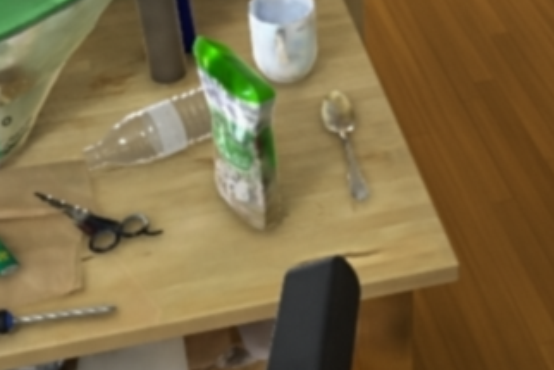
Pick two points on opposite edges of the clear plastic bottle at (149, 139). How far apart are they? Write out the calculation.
Real span ≈ 5.8 cm
Edge pixels: (138, 110), (157, 158)
Apparent span = √((157 − 138)² + (158 − 110)²) = 52 px
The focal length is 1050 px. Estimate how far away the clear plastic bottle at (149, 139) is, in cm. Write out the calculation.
Depth = focal length × real span ÷ apparent span = 1050 × 5.8 ÷ 52 = 117.1 cm
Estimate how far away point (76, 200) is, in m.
1.18
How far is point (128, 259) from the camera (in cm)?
110.2
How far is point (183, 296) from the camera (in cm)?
105.6
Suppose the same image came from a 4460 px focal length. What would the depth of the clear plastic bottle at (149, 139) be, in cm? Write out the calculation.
Depth = focal length × real span ÷ apparent span = 4460 × 5.8 ÷ 52 = 497.5 cm
